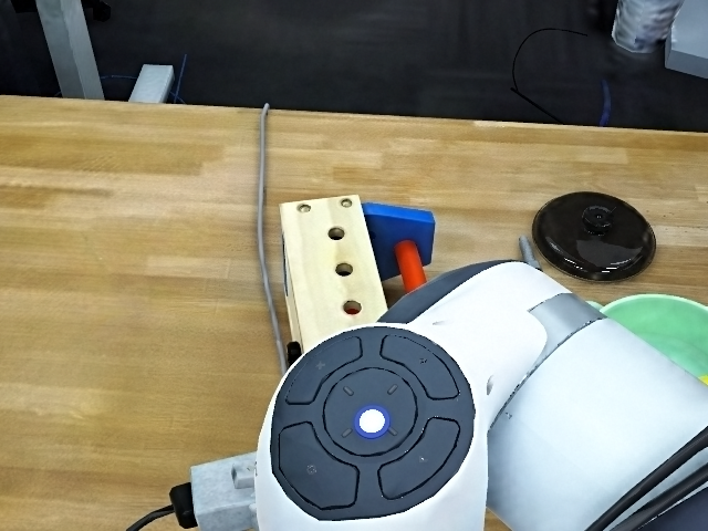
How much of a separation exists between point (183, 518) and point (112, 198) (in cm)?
56.3

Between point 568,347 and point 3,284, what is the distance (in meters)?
0.682

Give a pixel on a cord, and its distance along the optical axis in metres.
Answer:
(261,165), 0.992 metres

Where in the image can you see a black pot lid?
(621, 231)

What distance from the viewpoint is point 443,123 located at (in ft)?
3.467

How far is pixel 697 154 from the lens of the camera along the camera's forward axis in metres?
1.024

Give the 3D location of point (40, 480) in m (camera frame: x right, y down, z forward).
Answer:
(-0.257, 0.176, 0.753)

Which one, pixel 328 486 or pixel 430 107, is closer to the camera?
pixel 328 486

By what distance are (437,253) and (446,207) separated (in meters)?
0.067

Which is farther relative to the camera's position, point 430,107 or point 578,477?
point 430,107

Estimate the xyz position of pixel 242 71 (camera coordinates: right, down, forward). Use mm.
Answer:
(-286, -500, 2368)

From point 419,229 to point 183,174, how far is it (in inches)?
11.97

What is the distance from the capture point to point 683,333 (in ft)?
2.728

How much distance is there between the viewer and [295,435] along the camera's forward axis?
30.4 cm

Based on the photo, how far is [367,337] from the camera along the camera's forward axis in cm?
32.2

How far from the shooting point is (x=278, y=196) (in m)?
0.975

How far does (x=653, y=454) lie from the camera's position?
0.327m

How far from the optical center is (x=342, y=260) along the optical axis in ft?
2.468

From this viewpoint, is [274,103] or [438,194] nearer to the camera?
[438,194]
